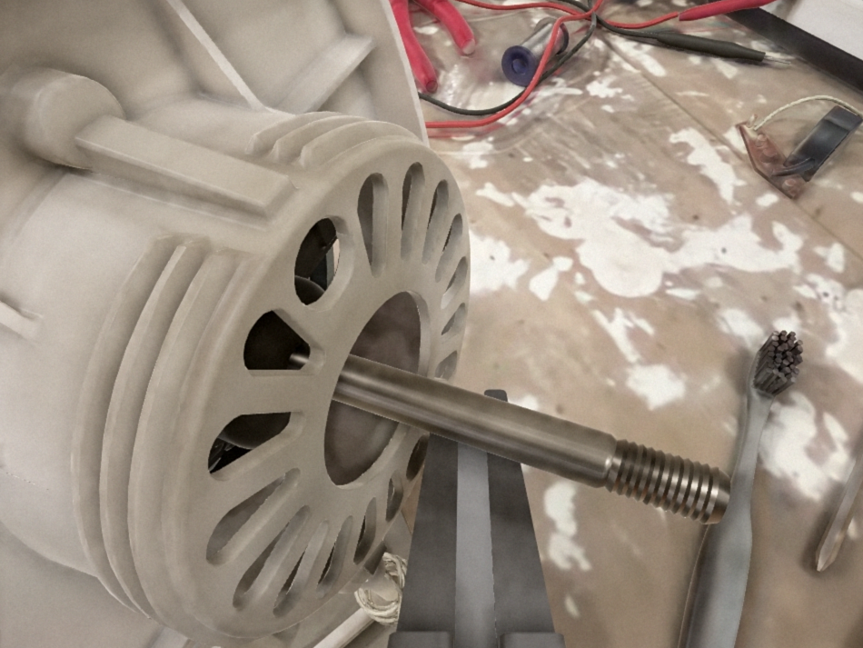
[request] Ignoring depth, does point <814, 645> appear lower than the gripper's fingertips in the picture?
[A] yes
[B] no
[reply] [A]
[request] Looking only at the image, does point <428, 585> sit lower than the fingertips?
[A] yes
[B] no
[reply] [A]
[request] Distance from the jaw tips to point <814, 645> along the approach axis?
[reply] 0.6 in
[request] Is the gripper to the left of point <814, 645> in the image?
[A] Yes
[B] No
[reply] [A]
